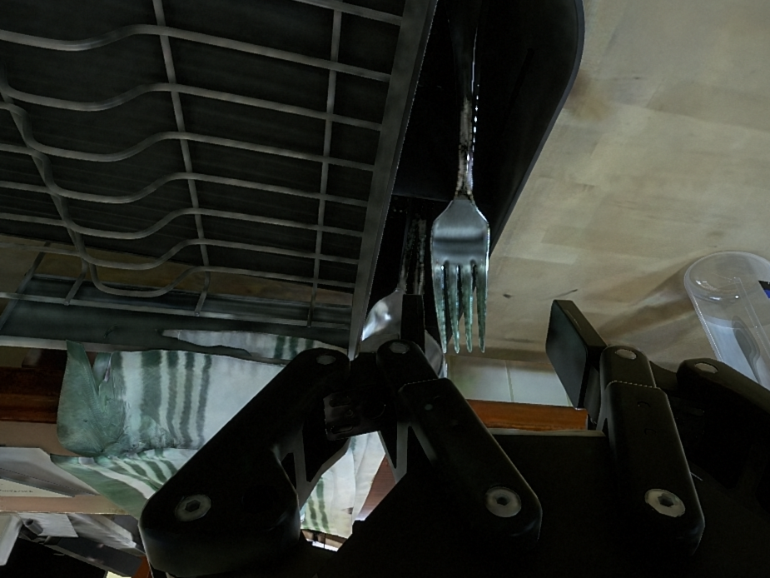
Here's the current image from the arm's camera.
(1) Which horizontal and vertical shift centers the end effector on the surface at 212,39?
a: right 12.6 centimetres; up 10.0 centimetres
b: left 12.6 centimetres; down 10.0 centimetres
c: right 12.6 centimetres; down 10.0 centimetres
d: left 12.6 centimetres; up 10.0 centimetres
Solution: d
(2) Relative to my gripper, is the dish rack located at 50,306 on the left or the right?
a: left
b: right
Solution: a
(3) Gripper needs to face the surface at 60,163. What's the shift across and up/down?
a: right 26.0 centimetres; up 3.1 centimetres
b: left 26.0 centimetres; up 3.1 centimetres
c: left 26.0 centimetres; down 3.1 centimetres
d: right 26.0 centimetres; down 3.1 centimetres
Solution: b
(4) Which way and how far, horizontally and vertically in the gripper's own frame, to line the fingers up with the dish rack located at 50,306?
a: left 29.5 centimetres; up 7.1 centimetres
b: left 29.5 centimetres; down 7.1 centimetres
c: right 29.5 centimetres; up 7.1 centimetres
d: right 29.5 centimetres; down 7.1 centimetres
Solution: b
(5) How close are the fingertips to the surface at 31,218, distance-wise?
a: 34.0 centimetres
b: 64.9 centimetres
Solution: a
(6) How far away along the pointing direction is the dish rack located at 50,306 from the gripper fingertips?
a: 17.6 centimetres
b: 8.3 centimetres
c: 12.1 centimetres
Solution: a
